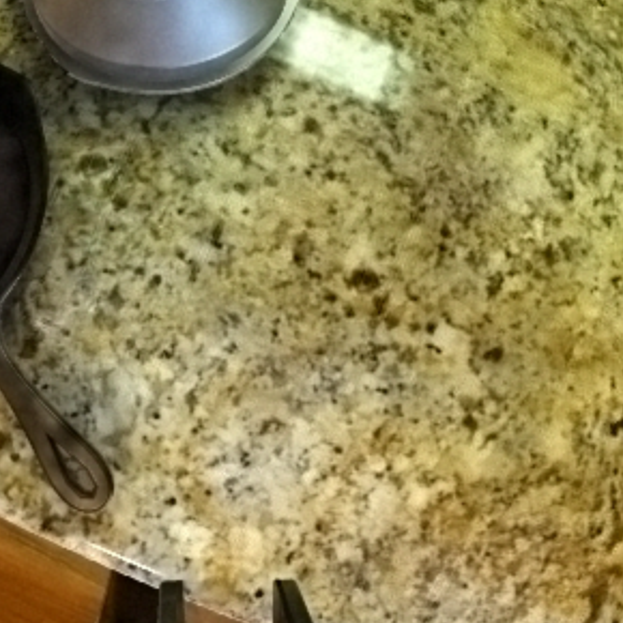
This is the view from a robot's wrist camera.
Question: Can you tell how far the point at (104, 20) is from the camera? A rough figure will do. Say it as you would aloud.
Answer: nine inches

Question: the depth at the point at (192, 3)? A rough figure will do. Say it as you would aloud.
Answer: ten inches

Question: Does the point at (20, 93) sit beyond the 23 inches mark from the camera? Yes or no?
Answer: no

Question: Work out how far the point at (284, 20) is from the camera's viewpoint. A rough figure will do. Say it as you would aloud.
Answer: eleven inches

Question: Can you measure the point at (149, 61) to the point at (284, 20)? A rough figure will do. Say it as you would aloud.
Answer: three inches

